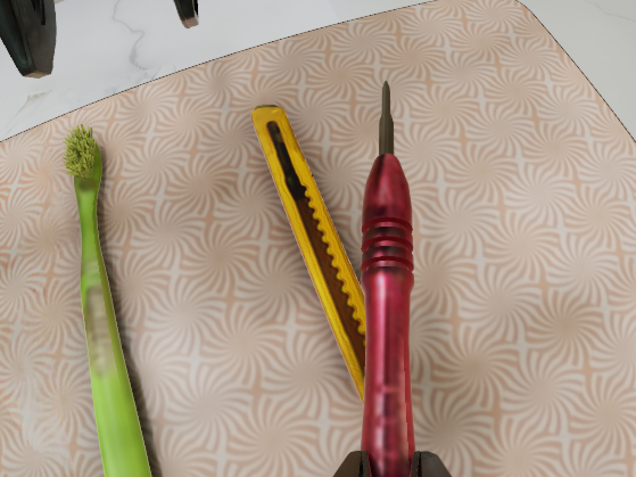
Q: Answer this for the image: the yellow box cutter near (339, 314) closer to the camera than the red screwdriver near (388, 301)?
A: no
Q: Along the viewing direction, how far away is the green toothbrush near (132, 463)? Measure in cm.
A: approx. 15.3 centimeters
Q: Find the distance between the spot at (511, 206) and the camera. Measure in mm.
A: approx. 195 millimeters
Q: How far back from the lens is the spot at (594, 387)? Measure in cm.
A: approx. 16.0 centimeters
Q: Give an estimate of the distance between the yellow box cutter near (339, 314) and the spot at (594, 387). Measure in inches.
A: approx. 3.5 inches
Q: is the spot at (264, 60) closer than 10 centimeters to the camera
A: no
